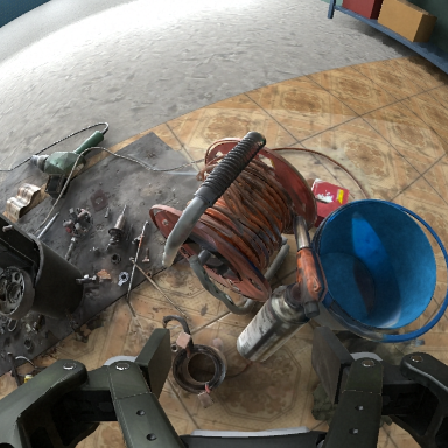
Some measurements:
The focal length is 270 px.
### Relative to the gripper, where exactly is the black metal motor housing at pixel (18, 249): left/right, above/below, ahead/behind?
a: 36.2 cm to the right, 1.6 cm up, 21.0 cm forward b: 36.2 cm to the left, 1.6 cm up, 21.0 cm forward
b

### Of the point at (177, 313) and the point at (200, 264), which is nearer to your fingertips?
a: the point at (200, 264) b: the point at (177, 313)
a

### what's the in-plane offset to the red cable reel at pixel (231, 193) from the tool tip's line
a: 0.8 cm to the left, 10.1 cm up b: 0.8 cm to the left, 10.1 cm down
a

